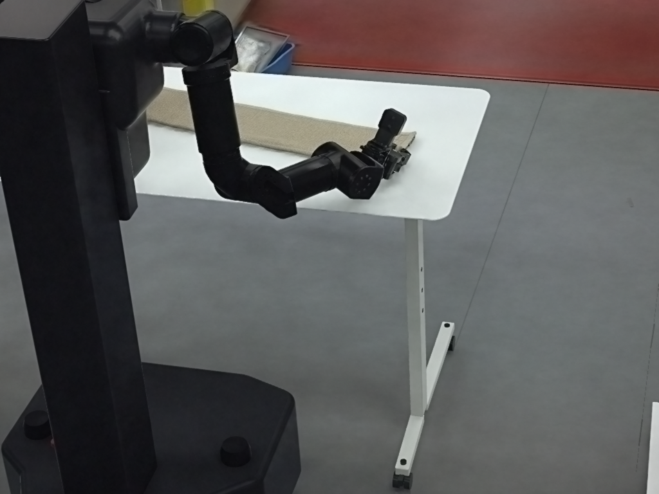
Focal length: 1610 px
Estimate the distance between the camera and point (451, 103). Round it.
Looks like 3.9 m.
How far off is point (277, 358) from whoever took this picture? Round it.
Its depth is about 4.4 m.
Distance, point (277, 358) to point (451, 103)? Round it.
I get 0.9 m.
